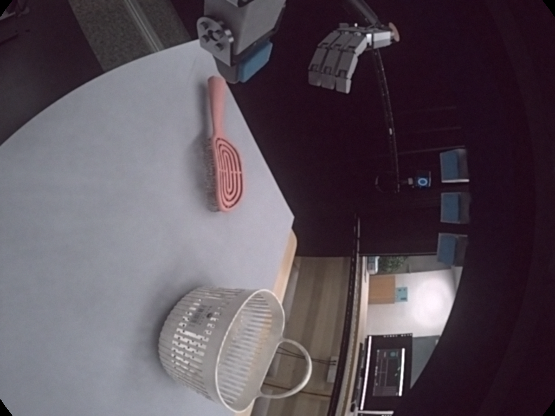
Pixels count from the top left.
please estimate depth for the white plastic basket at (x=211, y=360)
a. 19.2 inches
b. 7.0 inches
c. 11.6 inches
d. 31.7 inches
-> b.
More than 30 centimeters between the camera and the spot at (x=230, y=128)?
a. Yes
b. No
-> a.
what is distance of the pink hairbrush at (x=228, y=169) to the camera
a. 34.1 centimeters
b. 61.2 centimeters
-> a.
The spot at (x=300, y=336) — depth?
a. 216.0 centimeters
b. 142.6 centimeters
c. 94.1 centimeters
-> b.
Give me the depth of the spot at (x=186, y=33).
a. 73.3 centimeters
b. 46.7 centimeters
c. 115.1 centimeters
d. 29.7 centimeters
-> c.
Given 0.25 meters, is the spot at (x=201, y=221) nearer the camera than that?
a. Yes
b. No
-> b.
